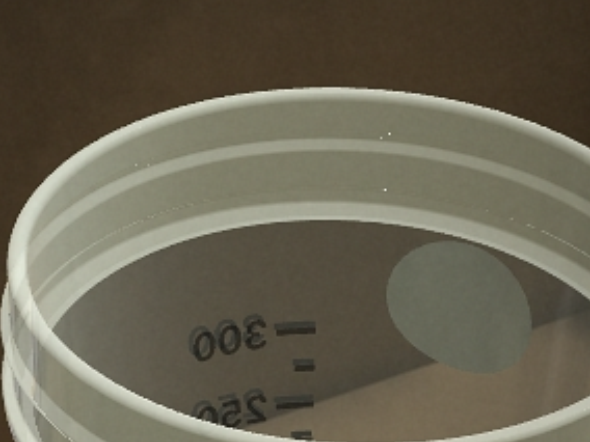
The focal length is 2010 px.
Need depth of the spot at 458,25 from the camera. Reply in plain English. Close to 16.7 inches.
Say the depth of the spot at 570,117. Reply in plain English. Approximately 17.9 inches.
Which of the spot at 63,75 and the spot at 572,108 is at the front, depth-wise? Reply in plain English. The spot at 63,75 is nearer the lens.
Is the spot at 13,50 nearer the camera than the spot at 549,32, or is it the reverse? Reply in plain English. The spot at 13,50 is the nearer one.
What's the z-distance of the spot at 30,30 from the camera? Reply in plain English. The camera is 14.5 inches from the spot at 30,30.
